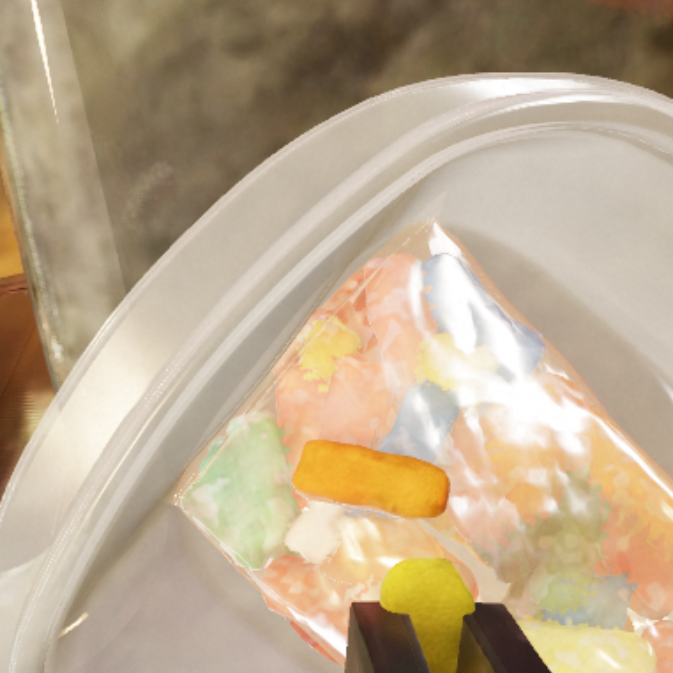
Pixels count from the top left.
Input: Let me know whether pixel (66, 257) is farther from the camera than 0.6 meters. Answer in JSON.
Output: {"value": false}
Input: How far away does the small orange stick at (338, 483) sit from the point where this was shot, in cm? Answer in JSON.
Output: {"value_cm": 23.3}
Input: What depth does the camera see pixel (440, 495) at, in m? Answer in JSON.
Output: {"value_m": 0.230}
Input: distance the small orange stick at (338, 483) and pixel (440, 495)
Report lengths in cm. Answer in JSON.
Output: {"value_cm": 1.9}
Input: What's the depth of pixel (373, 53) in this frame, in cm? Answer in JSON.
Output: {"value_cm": 25.8}
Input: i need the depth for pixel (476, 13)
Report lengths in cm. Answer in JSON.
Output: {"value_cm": 25.9}
